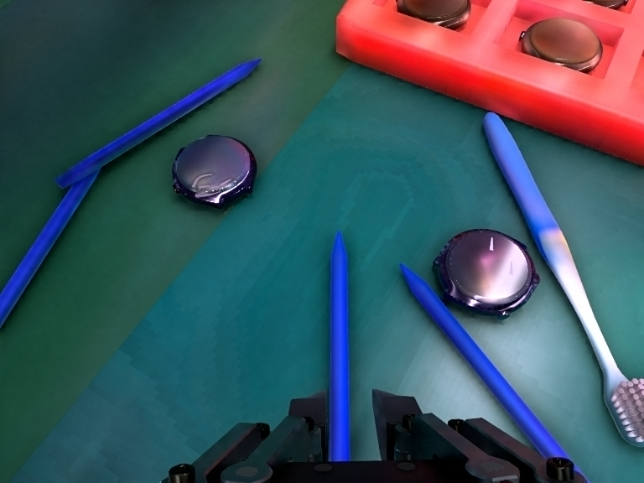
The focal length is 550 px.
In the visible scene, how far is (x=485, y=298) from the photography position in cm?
25.9

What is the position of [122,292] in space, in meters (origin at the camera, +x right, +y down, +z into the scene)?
(-0.103, 0.026, 0.280)

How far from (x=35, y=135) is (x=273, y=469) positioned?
0.967 feet

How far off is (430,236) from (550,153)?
0.096 meters

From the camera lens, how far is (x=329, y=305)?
0.898ft

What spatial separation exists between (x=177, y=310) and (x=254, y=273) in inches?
1.68

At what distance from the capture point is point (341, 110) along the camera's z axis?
34.4 centimetres

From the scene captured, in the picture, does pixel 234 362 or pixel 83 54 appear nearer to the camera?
pixel 234 362

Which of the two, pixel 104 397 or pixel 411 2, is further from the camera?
pixel 411 2

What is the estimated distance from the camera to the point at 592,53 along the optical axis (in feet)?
1.058

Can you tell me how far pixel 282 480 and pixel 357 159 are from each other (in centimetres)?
22.5

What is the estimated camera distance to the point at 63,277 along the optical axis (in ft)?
0.936

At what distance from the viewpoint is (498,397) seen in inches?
9.58

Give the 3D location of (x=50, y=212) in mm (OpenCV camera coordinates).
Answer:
(-153, -16, 307)

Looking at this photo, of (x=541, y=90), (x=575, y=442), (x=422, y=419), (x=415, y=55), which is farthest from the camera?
(x=415, y=55)

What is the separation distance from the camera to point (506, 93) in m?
0.323

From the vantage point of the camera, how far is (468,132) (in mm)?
332
